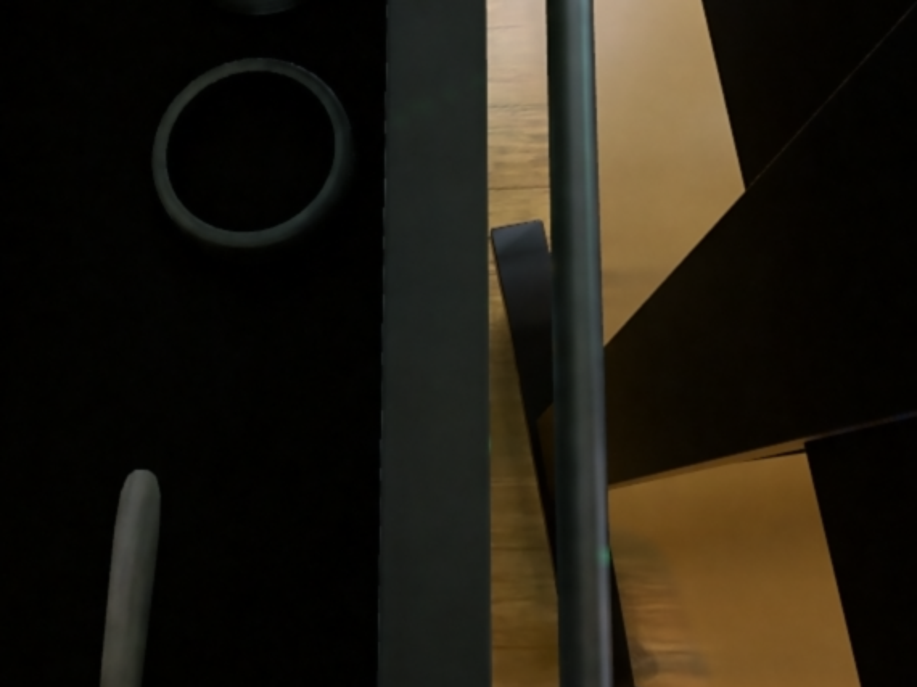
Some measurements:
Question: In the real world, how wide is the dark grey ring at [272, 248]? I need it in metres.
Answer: 0.086m wide.

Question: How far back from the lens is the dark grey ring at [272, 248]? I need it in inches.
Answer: I'd say 11.2in.

